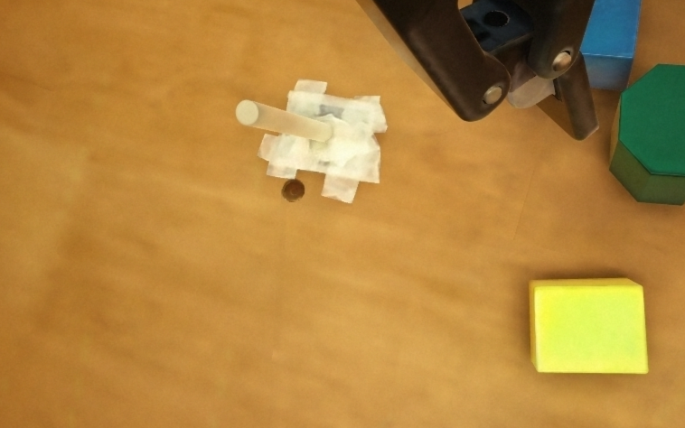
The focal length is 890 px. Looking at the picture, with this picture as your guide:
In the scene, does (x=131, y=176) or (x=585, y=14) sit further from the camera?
(x=131, y=176)

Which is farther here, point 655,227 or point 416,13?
point 655,227

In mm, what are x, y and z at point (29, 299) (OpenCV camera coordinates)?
(-126, 34, 359)

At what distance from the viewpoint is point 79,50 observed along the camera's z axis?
15.01 inches

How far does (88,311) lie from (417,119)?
150mm

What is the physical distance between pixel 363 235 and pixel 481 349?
0.061 m

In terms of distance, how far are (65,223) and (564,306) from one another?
202 millimetres

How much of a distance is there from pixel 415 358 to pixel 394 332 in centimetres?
1.2

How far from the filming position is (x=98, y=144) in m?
0.369

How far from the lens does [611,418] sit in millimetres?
304

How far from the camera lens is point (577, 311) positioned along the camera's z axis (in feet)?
0.939

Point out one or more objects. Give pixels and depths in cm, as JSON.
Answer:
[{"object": "taped upright stick", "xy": [343, 156], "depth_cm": 34.3}, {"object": "yellow block", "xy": [593, 313], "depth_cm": 28.5}]

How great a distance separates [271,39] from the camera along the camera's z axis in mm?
364

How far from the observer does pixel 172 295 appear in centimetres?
34.7

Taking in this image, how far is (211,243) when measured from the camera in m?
0.349

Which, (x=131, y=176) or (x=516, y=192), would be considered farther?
(x=131, y=176)

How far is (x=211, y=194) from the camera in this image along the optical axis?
1.160ft

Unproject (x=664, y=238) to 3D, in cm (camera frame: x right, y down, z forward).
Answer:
(11.4, 0.9, 31.4)
